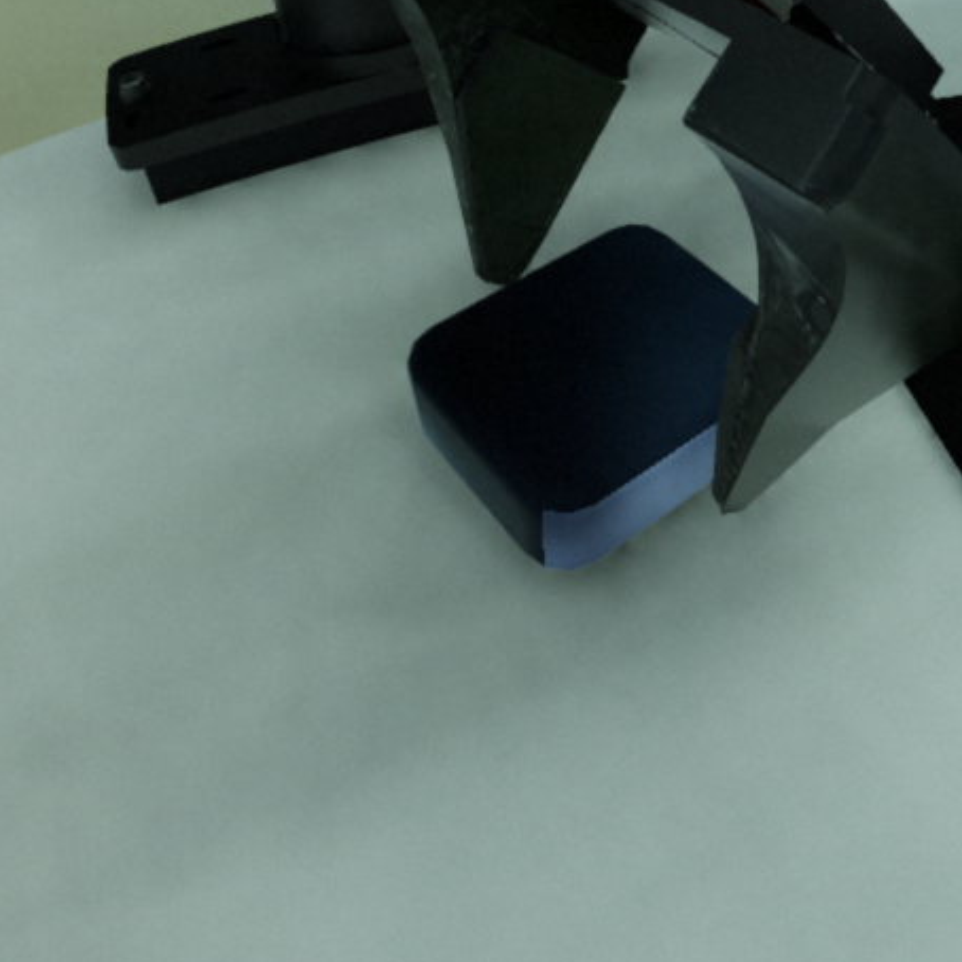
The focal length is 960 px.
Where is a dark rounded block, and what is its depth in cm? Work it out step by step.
Pixel: (598, 384)
Edge pixels: (462, 480), (737, 288)
Apparent span = √((737 - 462)² + (480 - 288)²) = 335 px
Real span ≈ 8.1 cm
Distance = focal length × real span / apparent span = 960 × 8.1 / 335 = 23.2 cm
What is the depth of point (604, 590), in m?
0.215
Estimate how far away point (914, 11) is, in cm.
37.7
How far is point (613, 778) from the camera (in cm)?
18.5
